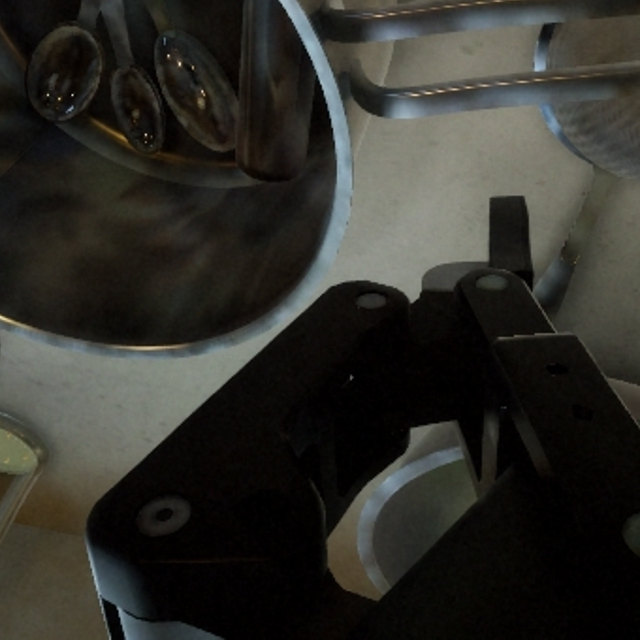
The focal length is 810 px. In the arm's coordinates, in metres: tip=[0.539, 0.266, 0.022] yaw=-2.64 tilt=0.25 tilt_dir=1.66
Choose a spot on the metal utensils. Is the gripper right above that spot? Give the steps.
Metal utensils: pixel (66, 74)
Going straight down, the gripper lands at: (601, 24)
Offset right in the picture ≈ -0.197 m
Offset up in the picture ≈ -0.039 m
Picture right, in the arm's axes = (cos(yaw), sin(yaw)) = (cos(-2.64), sin(-2.64)) = (-0.877, -0.481)
Picture up, in the arm's axes = (-sin(yaw), cos(yaw)) = (0.481, -0.877)
Move = offset right · picture right + offset up · picture up = -0.197 · (-0.877, -0.481) + (-0.039) · (0.481, -0.877) = (0.154, 0.129) m
Goal = tip + move = (0.539, 0.266) + (0.154, 0.129) = (0.693, 0.395) m
Length of the move = √(0.154² + 0.129²) = 0.201 m
Lined up (within 0.02 m)? 0.201 ≥ 0.02, so no
